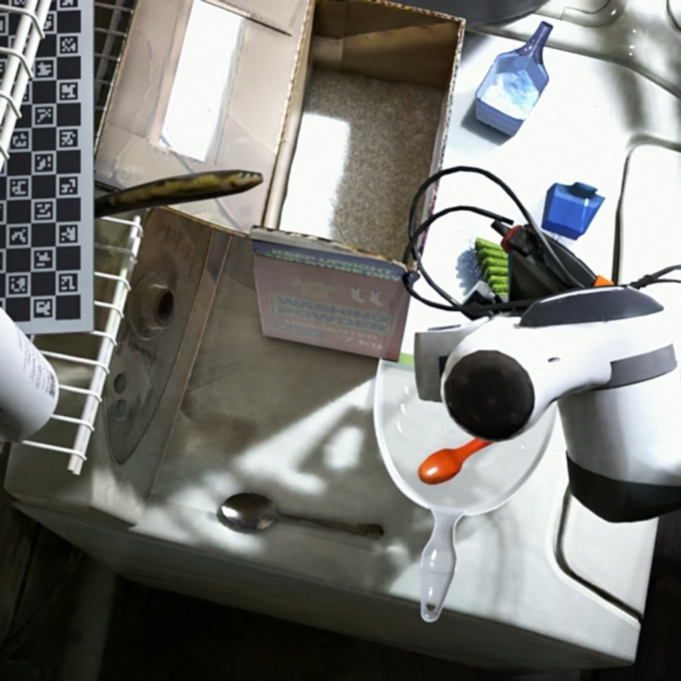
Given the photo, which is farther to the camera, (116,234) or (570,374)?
(116,234)

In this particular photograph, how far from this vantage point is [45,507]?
1237mm

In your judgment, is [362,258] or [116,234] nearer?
[362,258]

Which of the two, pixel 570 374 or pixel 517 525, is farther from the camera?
pixel 517 525

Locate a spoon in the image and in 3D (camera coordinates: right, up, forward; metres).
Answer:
[252,509], at (-0.094, -0.181, 1.249)

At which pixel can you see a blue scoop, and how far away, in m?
[575,200], 1.286 m

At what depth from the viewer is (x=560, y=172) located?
1.375 m

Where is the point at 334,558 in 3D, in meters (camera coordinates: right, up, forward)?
(-0.007, -0.230, 1.237)

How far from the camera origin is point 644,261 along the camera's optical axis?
137.9cm

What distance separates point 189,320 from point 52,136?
35.5 centimetres

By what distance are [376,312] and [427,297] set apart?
7.06 inches

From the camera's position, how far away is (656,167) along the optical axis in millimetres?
1416

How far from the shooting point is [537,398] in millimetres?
856

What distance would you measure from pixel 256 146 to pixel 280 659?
1.255 metres

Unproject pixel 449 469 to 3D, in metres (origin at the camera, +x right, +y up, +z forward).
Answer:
(0.117, -0.139, 1.263)

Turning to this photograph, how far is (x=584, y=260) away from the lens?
53.03 inches

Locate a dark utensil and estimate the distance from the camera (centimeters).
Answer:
(229,179), 94.8 centimeters

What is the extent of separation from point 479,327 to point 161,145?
0.317 meters

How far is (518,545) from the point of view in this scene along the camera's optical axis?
1248 mm

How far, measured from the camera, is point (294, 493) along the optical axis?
1.257 metres
